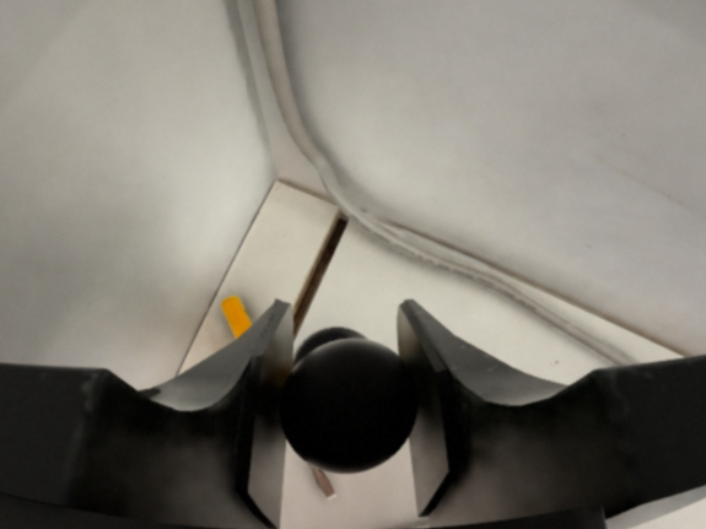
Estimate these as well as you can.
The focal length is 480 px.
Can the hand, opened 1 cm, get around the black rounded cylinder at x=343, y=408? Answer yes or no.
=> No
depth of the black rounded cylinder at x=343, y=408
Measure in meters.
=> It's roughly 0.096 m from the lens.
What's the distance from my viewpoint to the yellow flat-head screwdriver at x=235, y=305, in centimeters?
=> Somewhere near 28.5 cm.
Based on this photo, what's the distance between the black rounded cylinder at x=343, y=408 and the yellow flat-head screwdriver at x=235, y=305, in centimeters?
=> About 19.9 cm apart.
